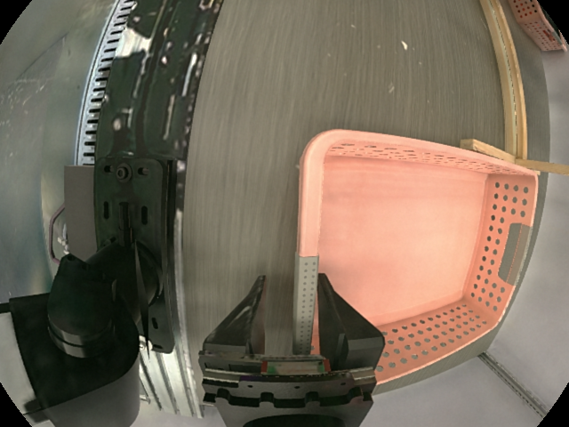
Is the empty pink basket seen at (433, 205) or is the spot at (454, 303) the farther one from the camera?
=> I'd go with the spot at (454, 303).
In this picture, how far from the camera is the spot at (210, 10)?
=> Estimated at 14.4 cm.
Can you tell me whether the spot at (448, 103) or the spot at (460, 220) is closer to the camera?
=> The spot at (448, 103) is closest.
